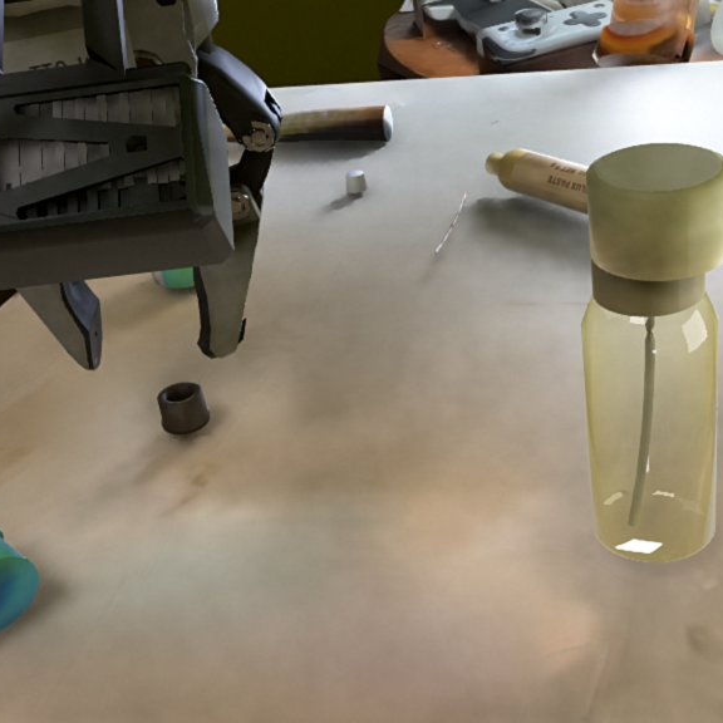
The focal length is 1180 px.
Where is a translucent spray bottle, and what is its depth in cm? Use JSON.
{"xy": [647, 358], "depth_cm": 26.3}
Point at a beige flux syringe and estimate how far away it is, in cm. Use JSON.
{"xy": [527, 175], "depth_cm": 49.0}
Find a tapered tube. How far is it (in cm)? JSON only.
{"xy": [372, 128], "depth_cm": 59.0}
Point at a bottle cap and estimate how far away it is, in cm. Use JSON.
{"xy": [670, 229], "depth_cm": 24.6}
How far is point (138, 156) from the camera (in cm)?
22.7
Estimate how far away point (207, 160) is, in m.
0.229
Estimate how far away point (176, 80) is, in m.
0.230
